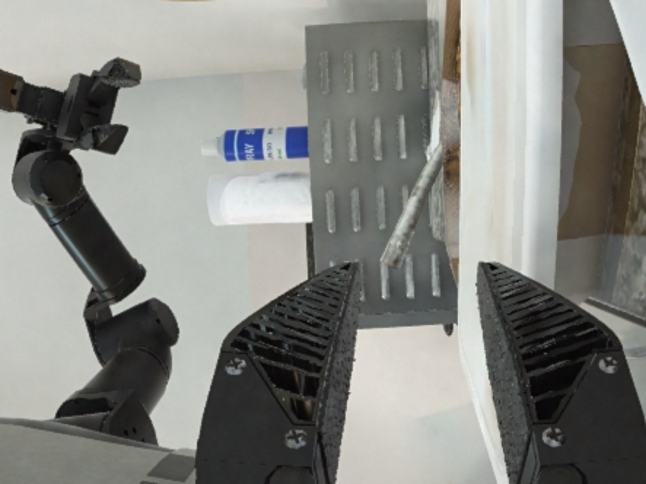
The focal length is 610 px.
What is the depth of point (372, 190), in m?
1.143
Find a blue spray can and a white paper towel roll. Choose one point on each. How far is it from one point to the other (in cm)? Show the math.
Blue spray can: pixel (234, 146), depth ≈ 115.5 cm
White paper towel roll: pixel (232, 209), depth ≈ 115.7 cm
Offset in the image plane ≈ 12.3 cm
Depth offset = 115.7 - 115.5 = 0.2 cm
Straight-line distance = √(offset in the image plane² + depth offset²) = √(12.3² + 0.2²) = 12.3 cm
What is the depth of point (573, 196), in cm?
25.4
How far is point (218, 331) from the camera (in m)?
1.771
